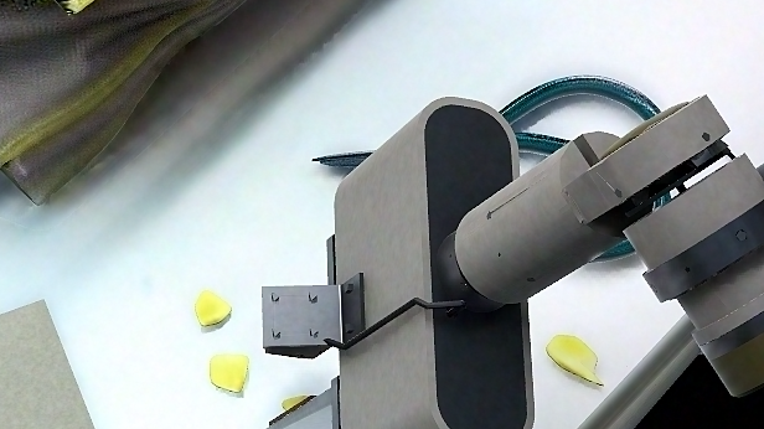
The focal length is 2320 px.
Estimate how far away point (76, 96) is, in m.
1.12
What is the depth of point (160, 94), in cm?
117.1
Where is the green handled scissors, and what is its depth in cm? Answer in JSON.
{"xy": [618, 91], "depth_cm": 117.2}
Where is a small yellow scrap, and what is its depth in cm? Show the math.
Pixel: (572, 357)
Endpoints: (554, 337), (602, 385)
Span in pixels = √((602 − 554)² + (385 − 337)²) = 68 px
Actual span ≈ 3.3 cm
Distance = focal length × actual span / span in pixels = 2320 × 3.3 / 68 = 112.6 cm
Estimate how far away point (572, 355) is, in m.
1.13
